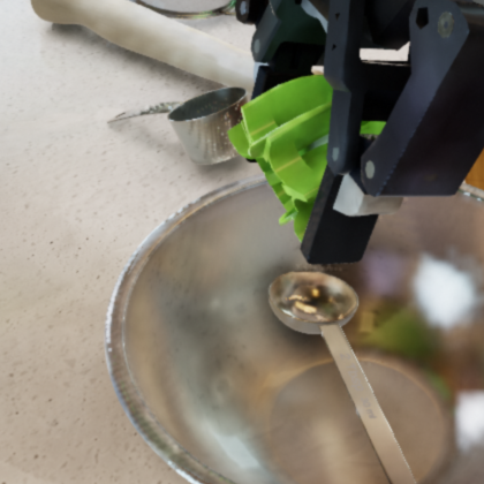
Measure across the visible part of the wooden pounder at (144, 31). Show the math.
Real size ≈ 3.4 cm
Edges: (136, 52), (154, 11)
Size in pixels = √((154 - 136)² + (52 - 11)²) = 45 px
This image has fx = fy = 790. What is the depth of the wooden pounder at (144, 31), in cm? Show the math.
Distance from the camera = focal length · real size / size in pixels = 790 · 3.4 / 45 = 59.7 cm
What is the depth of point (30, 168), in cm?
50.4
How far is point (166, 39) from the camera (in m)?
0.59
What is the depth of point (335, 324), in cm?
35.7
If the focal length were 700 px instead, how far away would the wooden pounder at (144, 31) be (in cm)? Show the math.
Distance from the camera = focal length · real size / size in pixels = 700 · 3.4 / 45 = 52.9 cm
